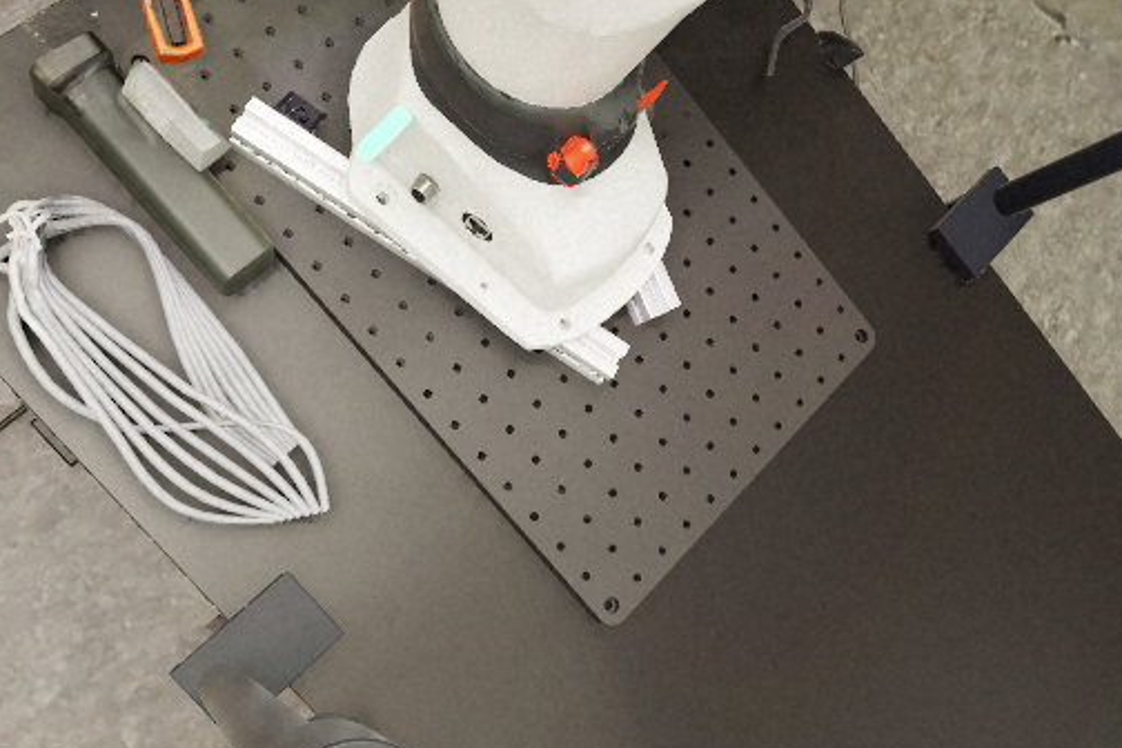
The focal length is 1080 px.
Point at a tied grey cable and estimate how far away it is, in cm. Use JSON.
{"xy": [203, 348], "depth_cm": 62.5}
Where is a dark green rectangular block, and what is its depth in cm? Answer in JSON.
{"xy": [203, 228], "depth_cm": 60.9}
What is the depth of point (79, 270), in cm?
61.5
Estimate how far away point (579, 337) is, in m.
0.674
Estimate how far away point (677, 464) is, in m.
0.719
